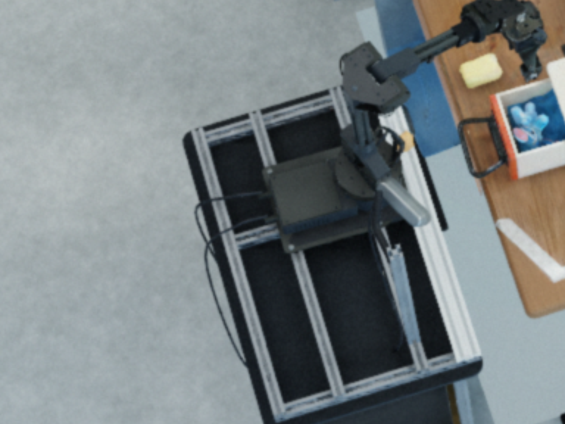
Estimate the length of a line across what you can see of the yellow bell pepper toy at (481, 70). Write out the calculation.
True span ≈ 5.9 cm
Edge pixels: (463, 77), (498, 64)
Span in pixels = √((498 - 463)² + (77 - 64)²) = 37 px
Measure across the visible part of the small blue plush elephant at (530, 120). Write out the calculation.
True span ≈ 6.7 cm
Edge pixels: (526, 104), (538, 144)
Span in pixels = √((538 - 526)² + (144 - 104)²) = 42 px
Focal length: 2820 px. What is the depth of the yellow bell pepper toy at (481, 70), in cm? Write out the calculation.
Distance from the camera = focal length · true span / span in pixels = 2820 · 5.9 / 37 = 449.7 cm
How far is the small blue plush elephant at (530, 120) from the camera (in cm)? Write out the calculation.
Distance from the camera = focal length · true span / span in pixels = 2820 · 6.7 / 42 = 449.9 cm
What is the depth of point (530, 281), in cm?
429.9
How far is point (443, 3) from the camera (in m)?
4.490
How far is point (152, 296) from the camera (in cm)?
502.9
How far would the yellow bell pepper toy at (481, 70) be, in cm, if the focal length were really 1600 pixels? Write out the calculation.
Distance from the camera = focal length · true span / span in pixels = 1600 · 5.9 / 37 = 255.1 cm
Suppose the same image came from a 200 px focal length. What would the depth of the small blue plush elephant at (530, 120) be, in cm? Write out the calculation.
Distance from the camera = focal length · true span / span in pixels = 200 · 6.7 / 42 = 31.9 cm
